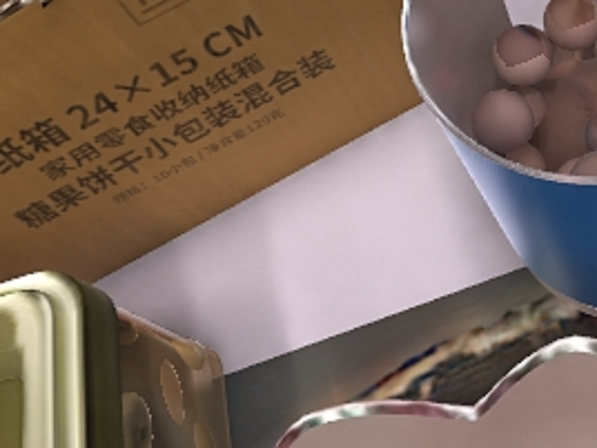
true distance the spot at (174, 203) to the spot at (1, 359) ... 11.7 cm
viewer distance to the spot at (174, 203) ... 36.3 cm
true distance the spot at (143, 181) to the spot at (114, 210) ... 2.0 cm
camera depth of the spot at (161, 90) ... 29.8 cm
